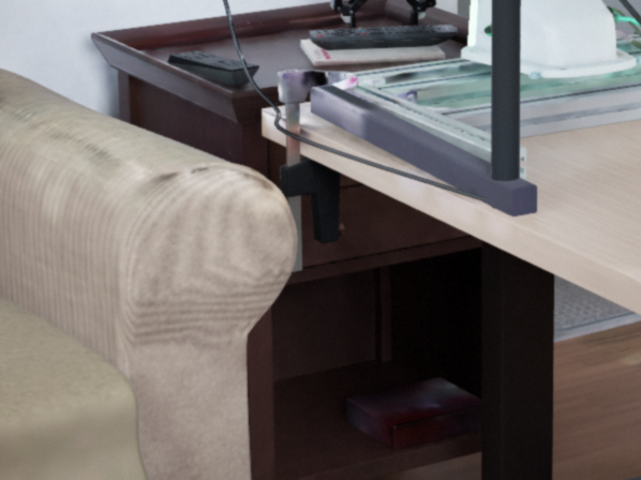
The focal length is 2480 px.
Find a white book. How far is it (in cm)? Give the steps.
Position in the image: (376, 54)
Edges: (305, 52), (444, 58)
Size in the image = sqrt((444 - 305)**2 + (58 - 52)**2) = 139 px
Actual size ~ 19.7 cm
Distance from the camera = focal length * actual size / size in the image = 2480 * 19.7 / 139 = 351.5 cm
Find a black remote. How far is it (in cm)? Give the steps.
Position in the image: (354, 34)
Edges: (310, 40), (456, 34)
Size in the image = sqrt((456 - 310)**2 + (40 - 34)**2) = 146 px
Actual size ~ 20.8 cm
Distance from the camera = focal length * actual size / size in the image = 2480 * 20.8 / 146 = 353.3 cm
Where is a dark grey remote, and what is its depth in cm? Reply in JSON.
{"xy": [221, 65], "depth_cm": 336.5}
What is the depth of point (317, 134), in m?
2.898
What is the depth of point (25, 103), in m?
3.039
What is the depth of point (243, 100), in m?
3.221
